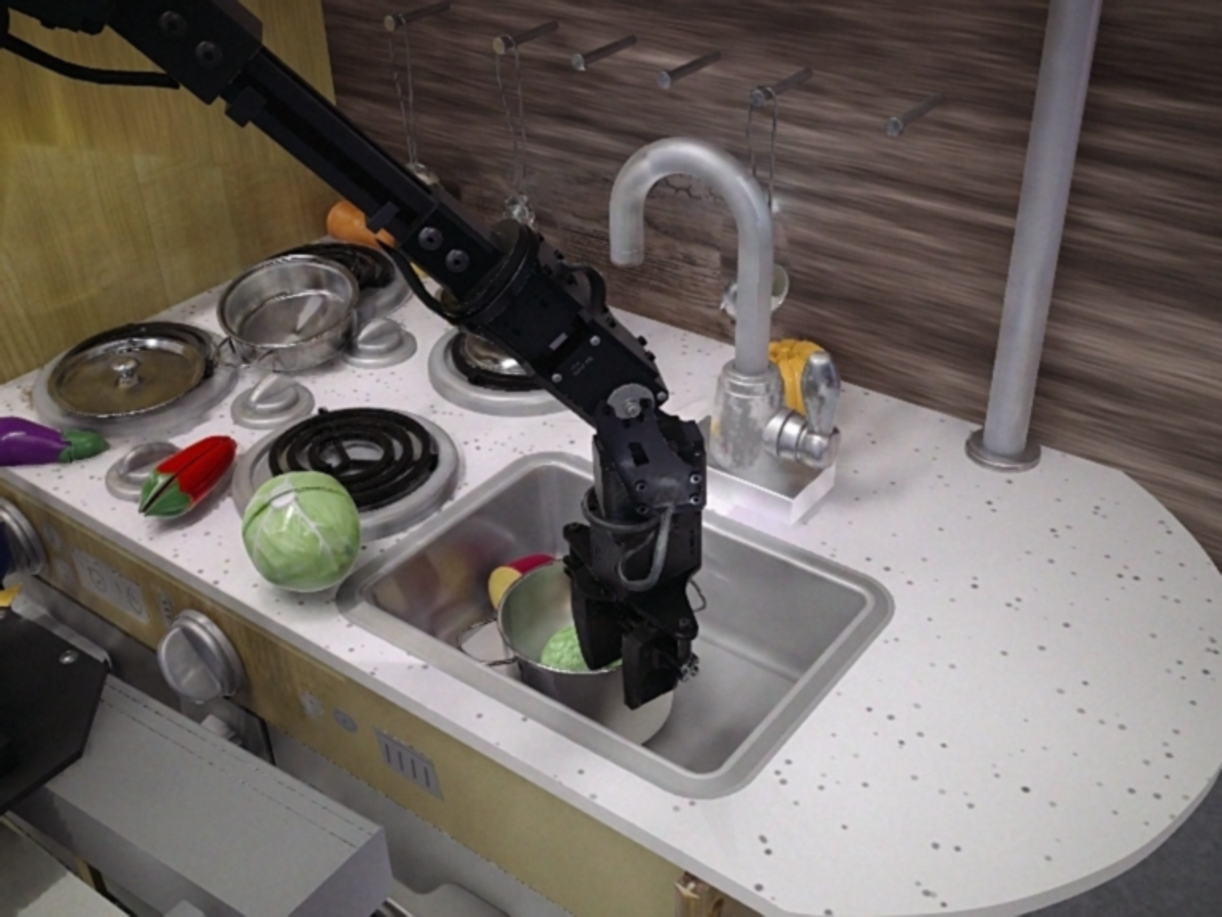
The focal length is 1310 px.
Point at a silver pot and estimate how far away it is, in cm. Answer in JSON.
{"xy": [306, 293], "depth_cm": 94.8}
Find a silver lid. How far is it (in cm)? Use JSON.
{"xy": [112, 374], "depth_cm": 84.6}
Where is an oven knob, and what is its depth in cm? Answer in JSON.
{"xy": [182, 666], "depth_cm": 73.7}
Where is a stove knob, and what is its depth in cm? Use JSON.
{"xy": [379, 330], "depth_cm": 90.5}
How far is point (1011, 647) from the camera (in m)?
0.645
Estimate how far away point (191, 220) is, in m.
0.970
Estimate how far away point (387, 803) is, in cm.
70.7
